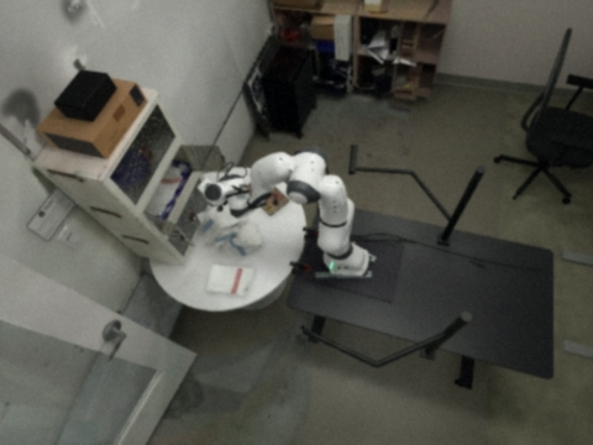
- width (the black case at pixel (89, 99)) (metres): 0.14
- the black case at pixel (89, 99) length estimate (metres): 0.21
- the white towel at pixel (232, 239)/the cardboard box at pixel (54, 134) farther from lens: white towel
- estimated width of the white towel at pixel (232, 239) (metres): 0.20
- Distance (the black case at pixel (89, 99), the white towel at pixel (232, 239)) (metres): 0.95
